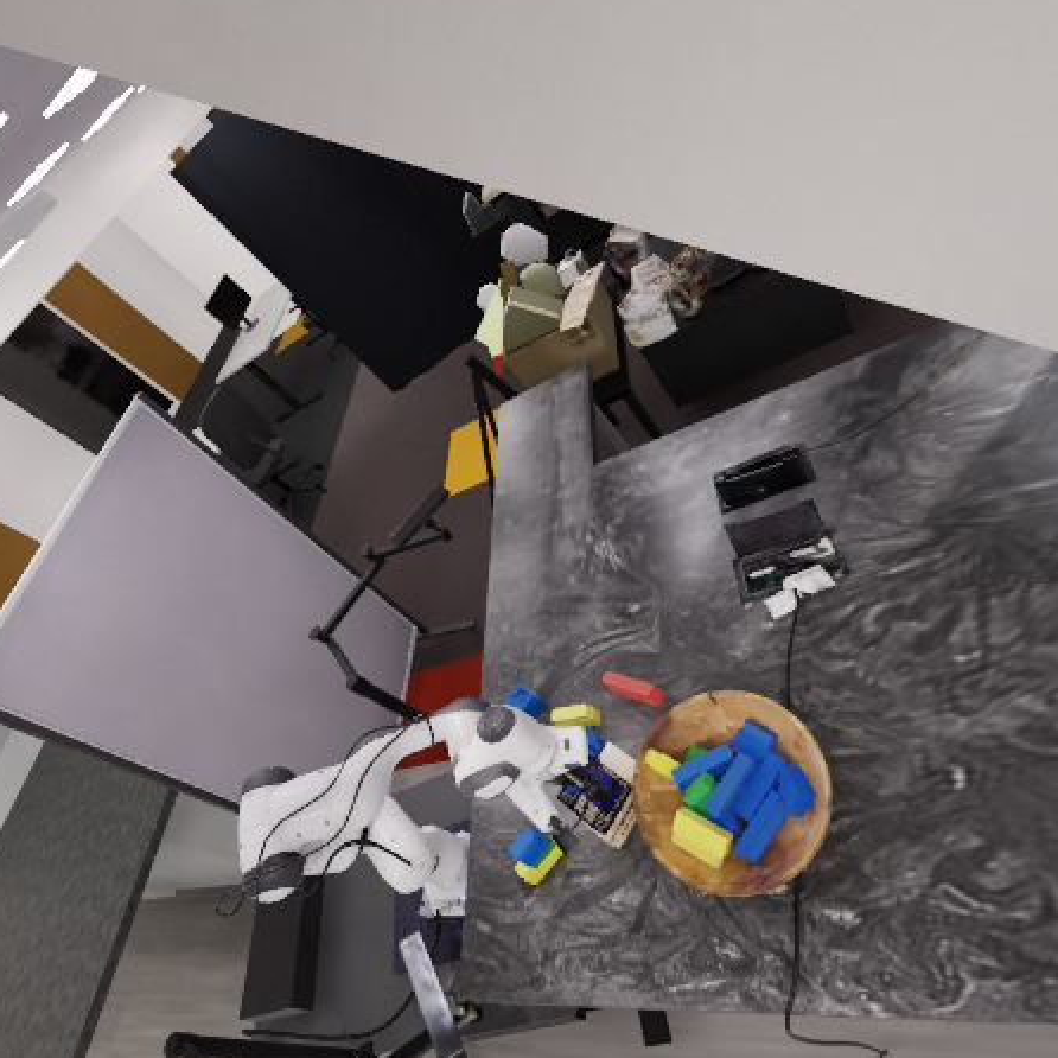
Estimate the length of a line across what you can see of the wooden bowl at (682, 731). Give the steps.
Physical span ~ 34.7 cm
Edge pixels: (731, 690), (731, 896)
Apparent span = 896 - 690 = 206 px
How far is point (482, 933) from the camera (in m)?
1.390
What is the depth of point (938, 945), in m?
0.966
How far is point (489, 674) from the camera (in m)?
1.784
